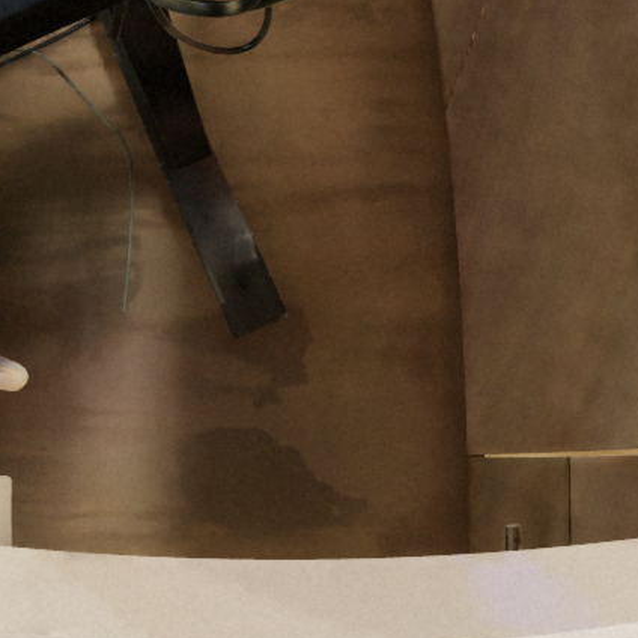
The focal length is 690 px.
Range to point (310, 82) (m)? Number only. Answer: 0.934
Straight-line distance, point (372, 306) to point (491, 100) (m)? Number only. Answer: 0.327
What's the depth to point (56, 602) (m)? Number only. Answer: 0.104
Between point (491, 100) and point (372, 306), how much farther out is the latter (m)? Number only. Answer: 0.246
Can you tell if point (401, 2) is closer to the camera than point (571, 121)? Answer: no
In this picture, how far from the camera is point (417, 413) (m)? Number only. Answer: 0.847
